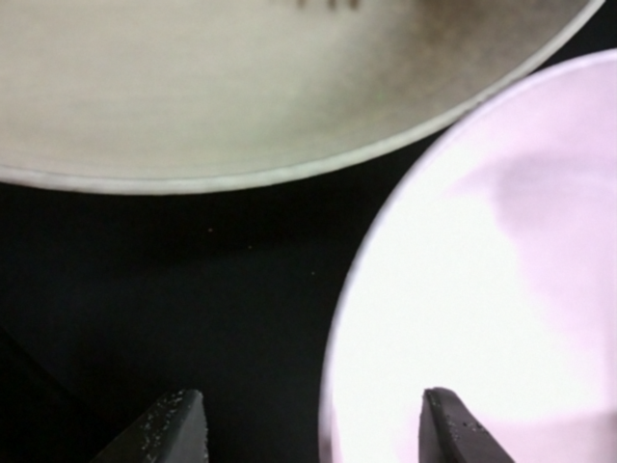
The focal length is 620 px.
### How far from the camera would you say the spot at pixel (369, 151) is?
9.3 cm

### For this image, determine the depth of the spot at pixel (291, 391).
14.0 cm

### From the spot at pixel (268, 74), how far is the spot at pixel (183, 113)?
2.1 cm

